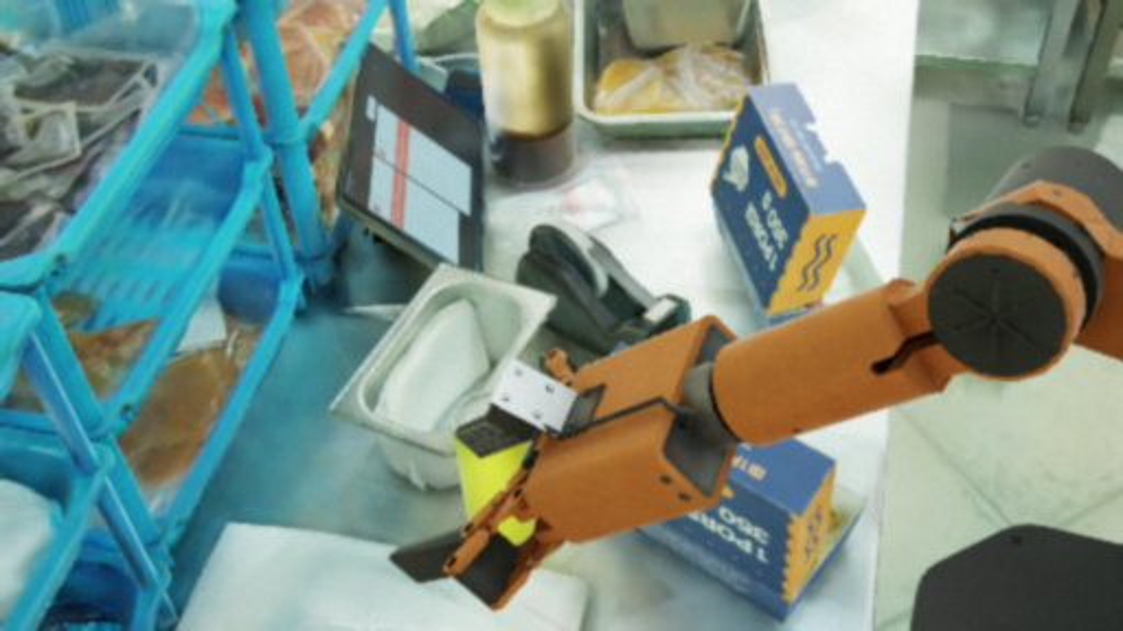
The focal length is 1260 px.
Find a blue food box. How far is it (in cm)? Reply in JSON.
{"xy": [790, 226], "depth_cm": 100.1}
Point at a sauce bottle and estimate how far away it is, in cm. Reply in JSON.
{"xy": [540, 128], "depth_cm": 118.9}
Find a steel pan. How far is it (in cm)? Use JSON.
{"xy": [498, 307], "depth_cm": 103.1}
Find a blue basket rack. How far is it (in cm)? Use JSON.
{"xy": [58, 469], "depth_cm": 79.9}
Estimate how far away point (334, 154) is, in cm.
126.1
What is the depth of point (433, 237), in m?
1.116
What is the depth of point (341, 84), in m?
1.090
